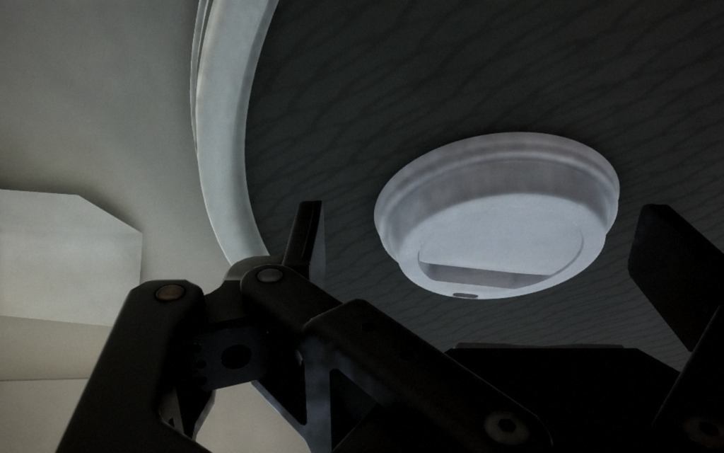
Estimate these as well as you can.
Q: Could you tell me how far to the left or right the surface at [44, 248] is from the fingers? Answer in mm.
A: Left by 195 mm.
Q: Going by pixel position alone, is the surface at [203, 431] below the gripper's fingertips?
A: Yes.
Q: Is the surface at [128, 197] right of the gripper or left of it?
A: Left.
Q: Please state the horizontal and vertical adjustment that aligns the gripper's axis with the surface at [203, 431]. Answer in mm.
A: Left by 152 mm / down by 254 mm.
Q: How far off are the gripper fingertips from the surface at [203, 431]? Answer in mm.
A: ~336 mm.
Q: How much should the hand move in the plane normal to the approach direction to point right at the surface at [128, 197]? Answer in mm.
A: Left by 138 mm / down by 30 mm.
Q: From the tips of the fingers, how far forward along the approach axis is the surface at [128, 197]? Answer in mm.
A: ~80 mm.
